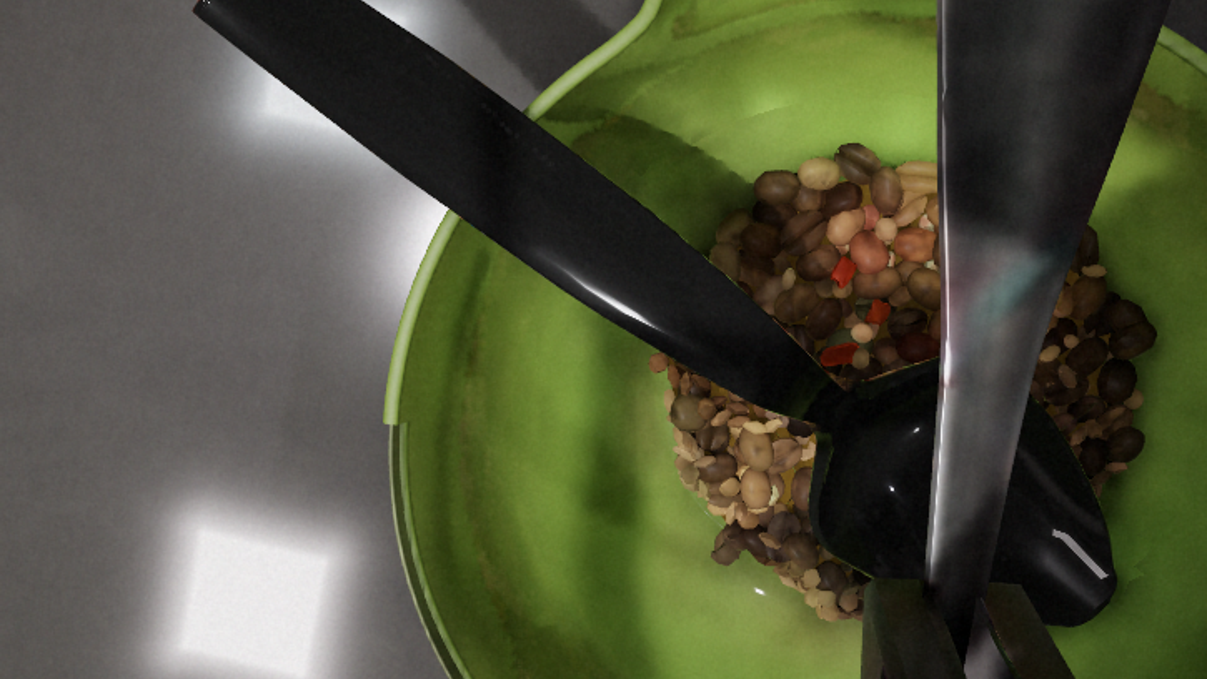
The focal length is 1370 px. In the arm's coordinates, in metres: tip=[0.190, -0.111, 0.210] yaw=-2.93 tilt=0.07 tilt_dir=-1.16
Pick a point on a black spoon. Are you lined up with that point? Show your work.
Black spoon: pixel (548, 192)
Going straight down, the gripper lands at: (838, 426)
Gap right in the picture ≈ -0.059 m
Gap up in the picture ≈ 0.050 m
Picture right, in the arm's axes = (cos(yaw), sin(yaw)) = (cos(-2.93), sin(-2.93)) = (-0.978, -0.210)
Picture up, in the arm's axes = (-sin(yaw), cos(yaw)) = (0.210, -0.978)
Move = gap right × picture right + gap up × picture up = -0.059 × (-0.978, -0.210) + 0.050 × (0.210, -0.978) = (0.068, -0.037) m
Target = tip + move = (0.190, -0.111) + (0.068, -0.037) = (0.258, -0.148) m
Distance to move = √(0.068² + (-0.037)²) = 0.077 m
Lined up (within 0.02 m)? 0.077 ≥ 0.02, so no
